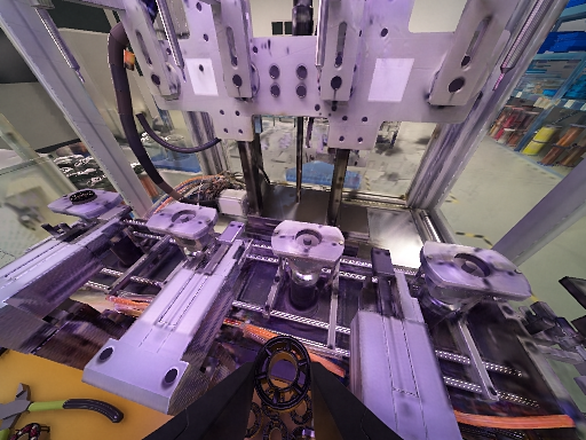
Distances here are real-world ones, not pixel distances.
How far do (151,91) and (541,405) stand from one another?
0.67 metres

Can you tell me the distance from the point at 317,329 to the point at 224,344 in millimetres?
126

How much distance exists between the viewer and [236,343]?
254 mm

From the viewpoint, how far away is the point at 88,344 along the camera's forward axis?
196mm

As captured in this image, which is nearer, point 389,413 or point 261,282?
point 389,413

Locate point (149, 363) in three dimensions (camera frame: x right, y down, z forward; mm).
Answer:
(-87, 87, 112)

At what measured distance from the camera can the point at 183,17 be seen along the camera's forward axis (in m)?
0.58

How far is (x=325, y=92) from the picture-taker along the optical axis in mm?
280

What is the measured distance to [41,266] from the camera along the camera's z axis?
6.55 inches

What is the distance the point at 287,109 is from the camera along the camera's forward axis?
327mm

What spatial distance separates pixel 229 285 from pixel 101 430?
8.75 inches

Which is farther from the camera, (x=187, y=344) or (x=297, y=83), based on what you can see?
(x=297, y=83)

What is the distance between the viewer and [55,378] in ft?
0.75

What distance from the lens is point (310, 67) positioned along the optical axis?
28.3 centimetres

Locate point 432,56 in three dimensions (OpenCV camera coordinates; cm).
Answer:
(18.6, -21.8, 24.7)

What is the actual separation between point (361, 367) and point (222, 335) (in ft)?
0.71

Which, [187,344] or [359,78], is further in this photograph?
[359,78]
